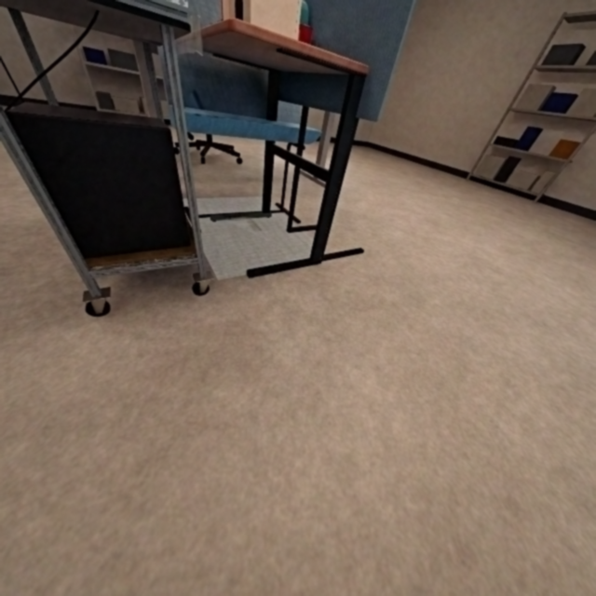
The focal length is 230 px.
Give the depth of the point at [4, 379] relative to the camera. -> 497 millimeters
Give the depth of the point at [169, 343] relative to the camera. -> 627 millimeters
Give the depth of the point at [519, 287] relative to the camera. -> 1199 millimeters
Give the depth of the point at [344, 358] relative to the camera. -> 678 millimeters
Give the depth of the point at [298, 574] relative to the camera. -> 356 millimeters
